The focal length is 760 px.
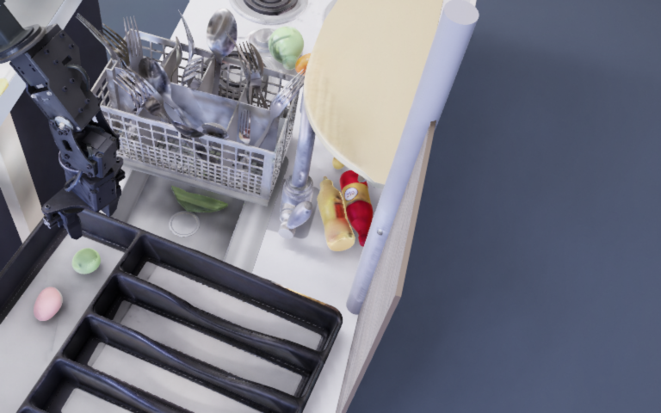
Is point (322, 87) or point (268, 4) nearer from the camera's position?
point (322, 87)

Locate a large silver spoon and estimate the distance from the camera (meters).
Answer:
(224, 21), 0.963 meters

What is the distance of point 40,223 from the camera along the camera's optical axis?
2.956ft

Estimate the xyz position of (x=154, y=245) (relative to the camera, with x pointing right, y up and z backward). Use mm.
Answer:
(-214, -48, -923)

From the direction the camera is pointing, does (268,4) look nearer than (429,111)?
No

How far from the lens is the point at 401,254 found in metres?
0.57

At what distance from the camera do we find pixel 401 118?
0.82 meters

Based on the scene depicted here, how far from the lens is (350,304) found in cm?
92.4

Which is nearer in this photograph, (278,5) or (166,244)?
(166,244)

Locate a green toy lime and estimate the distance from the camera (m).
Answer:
(90, 257), 0.894 m

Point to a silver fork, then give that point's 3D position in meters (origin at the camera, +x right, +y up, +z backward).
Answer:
[145, 99], at (-0.218, 0.127, -0.897)

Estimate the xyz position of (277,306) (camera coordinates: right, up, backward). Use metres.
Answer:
(-0.064, -0.122, -0.924)

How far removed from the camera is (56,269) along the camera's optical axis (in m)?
0.91

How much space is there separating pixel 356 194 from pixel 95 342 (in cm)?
36.9

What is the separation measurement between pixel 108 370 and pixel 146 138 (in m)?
0.29

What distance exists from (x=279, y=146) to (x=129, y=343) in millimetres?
293

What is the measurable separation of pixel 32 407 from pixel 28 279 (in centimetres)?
17.9

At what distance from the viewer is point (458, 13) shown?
21.50 inches

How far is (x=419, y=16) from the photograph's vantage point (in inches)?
35.86

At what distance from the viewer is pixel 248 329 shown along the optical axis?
884 millimetres
